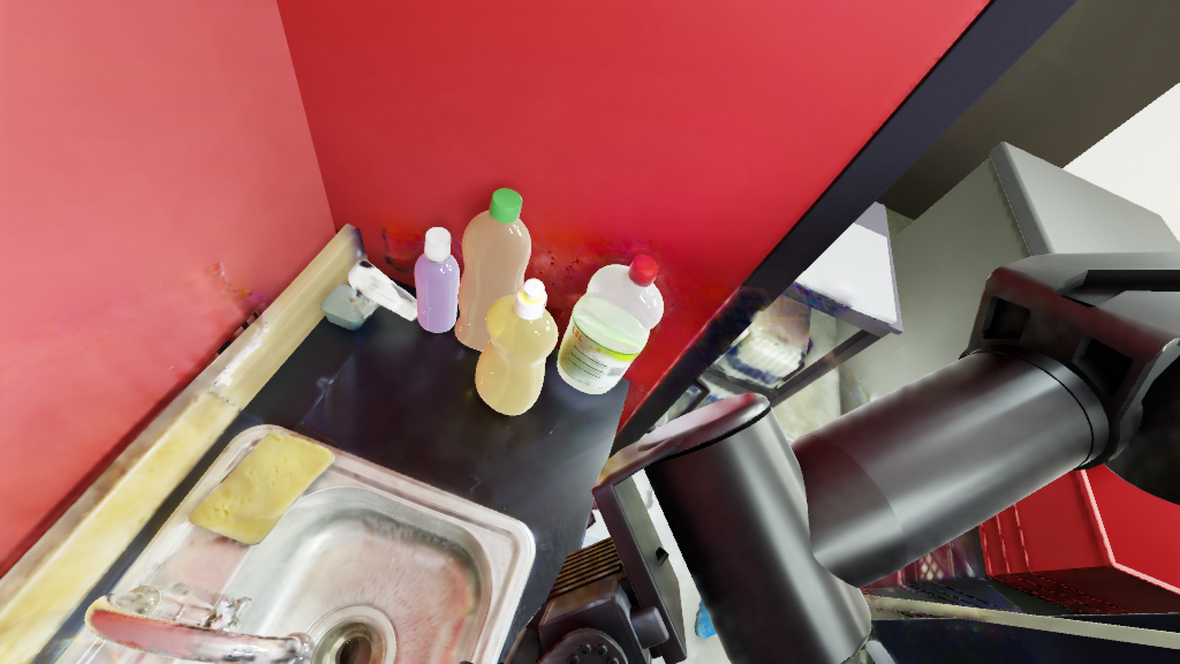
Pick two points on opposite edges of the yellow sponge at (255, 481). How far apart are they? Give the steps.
Real span: about 7.5 cm
Edges: (237, 465), (288, 511)
Span in pixels = sqrt((288 - 237)^2 + (511 - 465)^2) = 69 px
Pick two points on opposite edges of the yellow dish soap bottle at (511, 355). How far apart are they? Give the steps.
Real span: about 7.8 cm
Edges: (485, 346), (544, 366)
Span in pixels = sqrt((544 - 485)^2 + (366 - 346)^2) = 62 px
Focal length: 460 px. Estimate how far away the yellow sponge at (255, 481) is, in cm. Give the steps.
Distance from the camera = focal length * real span / span in pixels = 460 * 7.5 / 69 = 50.0 cm
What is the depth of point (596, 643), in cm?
20.0
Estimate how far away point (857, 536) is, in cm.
21.4
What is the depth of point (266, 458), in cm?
51.7
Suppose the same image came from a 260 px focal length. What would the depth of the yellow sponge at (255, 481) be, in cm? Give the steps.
Distance from the camera = focal length * real span / span in pixels = 260 * 7.5 / 69 = 28.3 cm
